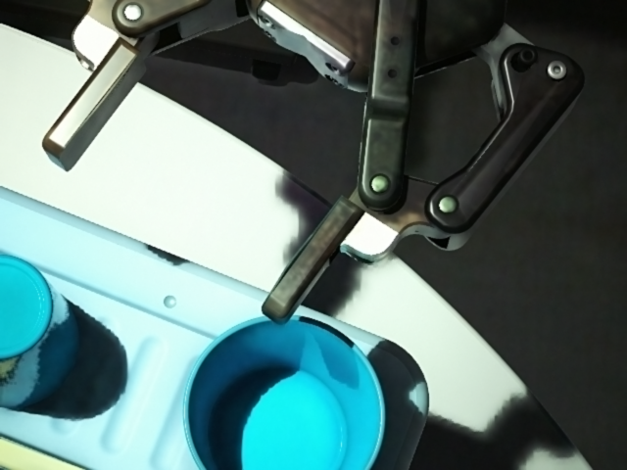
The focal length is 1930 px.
**Can you tell how far the surface at column 82, row 190 is from the camera? No need to be exact.**
Roughly 71 centimetres from the viewpoint.

**what depth is the surface at column 422, row 153 at
No need to be exact.**
It's roughly 183 centimetres from the lens.

**What's the depth to the surface at column 426, row 442? No need to be exact.**
About 70 centimetres.

**Is the surface at column 617, row 455 out past 280 centimetres from the camera?**
No

**Determine the distance from the surface at column 82, row 190 to the surface at column 365, row 415. No need to be exact.**
roughly 19 centimetres

**Is it the case that the surface at column 365, row 415 lies farther from the camera than the surface at column 349, row 123?**
No

**Depth estimate for the surface at column 567, row 98, please. No need to be exact.**
It's about 52 centimetres away.

